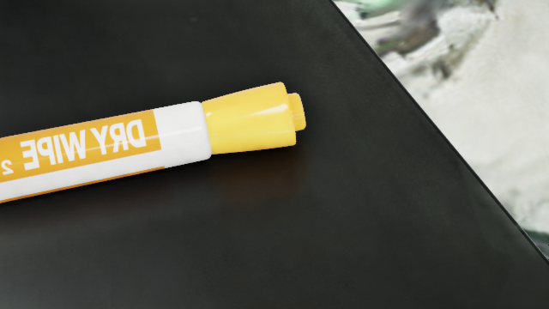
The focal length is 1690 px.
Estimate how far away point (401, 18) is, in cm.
156.8
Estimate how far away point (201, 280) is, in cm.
44.7
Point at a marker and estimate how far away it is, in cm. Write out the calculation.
Location: (147, 145)
Edge pixels: (94, 120), (107, 180)
Apparent size = √((107 − 94)² + (180 − 120)²) = 61 px
Real size ≈ 1.7 cm
Depth = focal length × real size / apparent size = 1690 × 1.7 / 61 = 47.1 cm
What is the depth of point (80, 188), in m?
0.464
